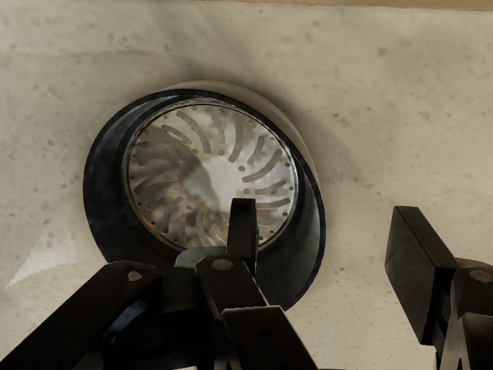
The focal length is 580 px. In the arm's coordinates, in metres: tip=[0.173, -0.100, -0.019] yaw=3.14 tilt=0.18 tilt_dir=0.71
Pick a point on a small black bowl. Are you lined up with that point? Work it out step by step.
Small black bowl: at (276, 260)
Where the gripper would land: (321, 207)
Offset right in the image ~ -0.013 m
Offset up in the image ~ -0.039 m
Image right, in the arm's axes = (cos(yaw), sin(yaw)) = (cos(3.14), sin(3.14)) = (-1.000, 0.002)
Image up, in the arm's axes = (-sin(yaw), cos(yaw)) = (-0.002, -1.000)
Move = offset right * image right + offset up * image up = -0.013 * (-1.000, 0.002) + (-0.039) * (-0.002, -1.000) = (0.013, 0.039) m
New position = tip + move = (0.173, -0.100) + (0.013, 0.039) = (0.186, -0.061) m
Length of the move = sqrt(0.013**2 + 0.039**2) = 0.041 m
Lined up (within 0.02 m)? 0.041 >= 0.02, so no
